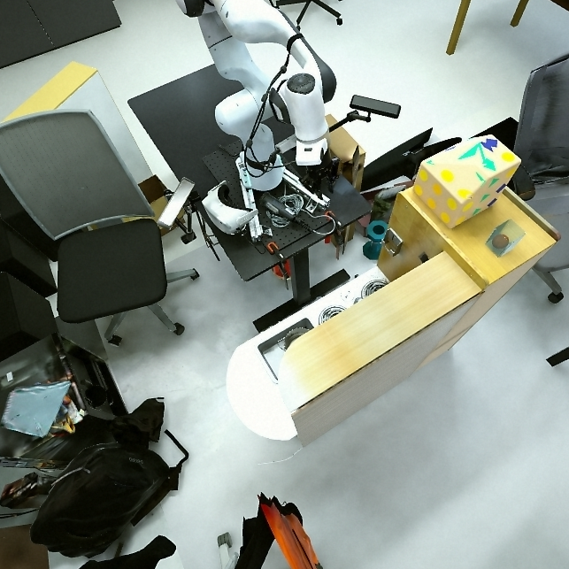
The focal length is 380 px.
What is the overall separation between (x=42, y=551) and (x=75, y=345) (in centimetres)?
87.3

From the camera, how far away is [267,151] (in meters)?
1.401

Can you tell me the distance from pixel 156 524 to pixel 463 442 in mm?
1440

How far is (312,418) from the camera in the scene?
1.164 metres

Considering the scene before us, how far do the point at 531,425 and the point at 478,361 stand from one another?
0.360 meters

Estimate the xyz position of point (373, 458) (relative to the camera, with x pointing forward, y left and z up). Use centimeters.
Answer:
(175.6, -41.5, -80.9)

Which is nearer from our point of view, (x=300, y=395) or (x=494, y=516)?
(x=300, y=395)

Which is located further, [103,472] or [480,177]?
[103,472]

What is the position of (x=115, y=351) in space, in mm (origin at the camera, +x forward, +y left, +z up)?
(2099, 908, -363)

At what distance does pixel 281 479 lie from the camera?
5.737ft

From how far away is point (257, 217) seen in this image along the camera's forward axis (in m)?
1.499

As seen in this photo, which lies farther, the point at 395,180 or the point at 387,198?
the point at 395,180

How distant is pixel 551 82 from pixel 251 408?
167.8 cm

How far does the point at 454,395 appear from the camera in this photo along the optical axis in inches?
73.10

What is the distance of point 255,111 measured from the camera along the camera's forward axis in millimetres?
1240

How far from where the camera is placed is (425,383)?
1893 mm

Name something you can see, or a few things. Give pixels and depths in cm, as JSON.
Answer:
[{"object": "black backpack", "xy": [133, 423], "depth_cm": 166.0}, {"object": "white vr headset", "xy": [225, 220], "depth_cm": 138.4}, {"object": "patterned block", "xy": [458, 183], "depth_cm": 101.6}, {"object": "chair", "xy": [81, 167], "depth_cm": 164.2}, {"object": "light blue folded cloth", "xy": [39, 404], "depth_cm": 143.1}]

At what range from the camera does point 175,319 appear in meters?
2.159
